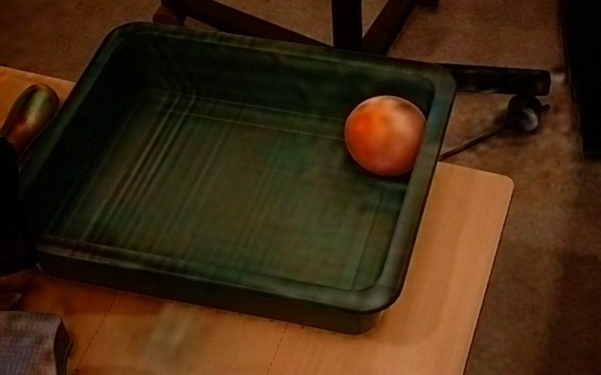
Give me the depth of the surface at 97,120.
approximately 952 millimetres
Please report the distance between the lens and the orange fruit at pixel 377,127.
approximately 882 millimetres
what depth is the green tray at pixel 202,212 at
approximately 915 millimetres
